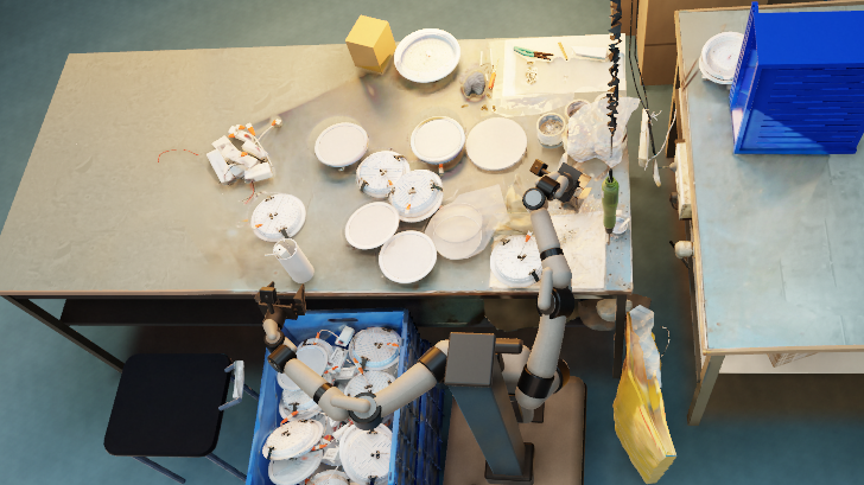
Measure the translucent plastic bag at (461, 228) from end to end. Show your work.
Real size ~ 24.6 cm
Edges: (435, 246), (503, 201)
Size in pixels = sqrt((503 - 435)**2 + (246 - 201)**2) = 82 px
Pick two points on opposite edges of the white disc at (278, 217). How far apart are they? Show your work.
Real size ~ 16.6 cm
Edges: (251, 217), (304, 217)
Size in pixels = 304 - 251 = 53 px
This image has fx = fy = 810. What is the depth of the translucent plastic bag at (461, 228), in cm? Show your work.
Distance from the camera = focal length * real size / size in pixels = 810 * 24.6 / 82 = 243.0 cm
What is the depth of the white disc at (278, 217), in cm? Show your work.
Distance from the camera = focal length * real size / size in pixels = 810 * 16.6 / 53 = 253.7 cm
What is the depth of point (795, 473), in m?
2.866
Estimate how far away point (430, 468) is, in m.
2.814
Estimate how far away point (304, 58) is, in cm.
289.2
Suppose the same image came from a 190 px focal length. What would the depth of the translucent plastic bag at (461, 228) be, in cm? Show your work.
Distance from the camera = focal length * real size / size in pixels = 190 * 24.6 / 82 = 57.0 cm
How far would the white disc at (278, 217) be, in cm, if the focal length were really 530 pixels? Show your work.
Distance from the camera = focal length * real size / size in pixels = 530 * 16.6 / 53 = 166.0 cm
